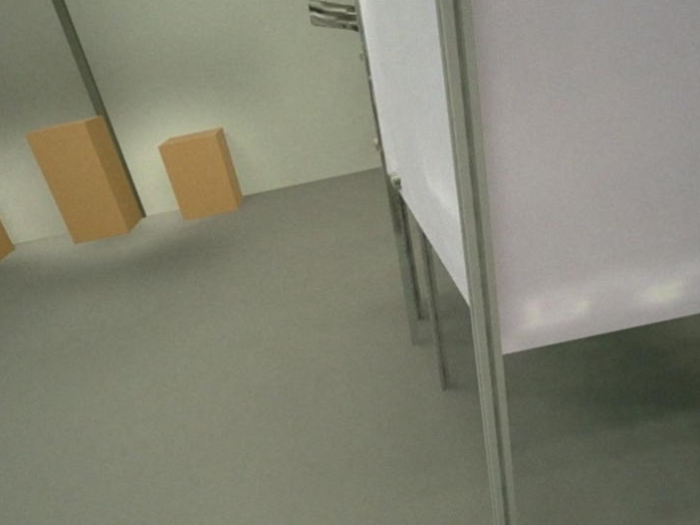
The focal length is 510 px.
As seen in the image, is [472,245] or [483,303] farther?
[483,303]

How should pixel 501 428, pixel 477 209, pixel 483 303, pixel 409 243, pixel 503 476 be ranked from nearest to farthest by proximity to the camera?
pixel 477 209 < pixel 483 303 < pixel 501 428 < pixel 503 476 < pixel 409 243

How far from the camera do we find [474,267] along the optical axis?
2.023ft

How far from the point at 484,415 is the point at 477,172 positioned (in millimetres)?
368

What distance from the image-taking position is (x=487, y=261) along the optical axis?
615 millimetres

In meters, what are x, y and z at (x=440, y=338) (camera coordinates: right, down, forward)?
(0.290, 0.244, 1.618)

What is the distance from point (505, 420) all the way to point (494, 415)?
0.053ft

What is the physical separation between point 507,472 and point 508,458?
0.028 metres

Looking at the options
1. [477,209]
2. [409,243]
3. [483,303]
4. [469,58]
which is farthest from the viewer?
[409,243]

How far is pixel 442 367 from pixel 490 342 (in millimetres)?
1016

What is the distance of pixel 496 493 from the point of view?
0.775 m

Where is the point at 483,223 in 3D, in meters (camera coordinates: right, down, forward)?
(0.157, -0.046, 0.594)

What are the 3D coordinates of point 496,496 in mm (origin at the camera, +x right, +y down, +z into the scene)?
(226, 360, 777)

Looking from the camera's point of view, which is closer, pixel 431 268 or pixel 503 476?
pixel 503 476

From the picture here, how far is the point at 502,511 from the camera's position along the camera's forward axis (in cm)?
79.2

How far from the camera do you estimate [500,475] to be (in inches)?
30.41

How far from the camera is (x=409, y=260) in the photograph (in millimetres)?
1997

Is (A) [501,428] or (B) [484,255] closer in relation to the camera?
(B) [484,255]

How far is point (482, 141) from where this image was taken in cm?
55.5

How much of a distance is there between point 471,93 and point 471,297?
257mm

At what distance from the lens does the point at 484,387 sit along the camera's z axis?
69.2cm

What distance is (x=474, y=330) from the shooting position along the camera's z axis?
0.676 meters
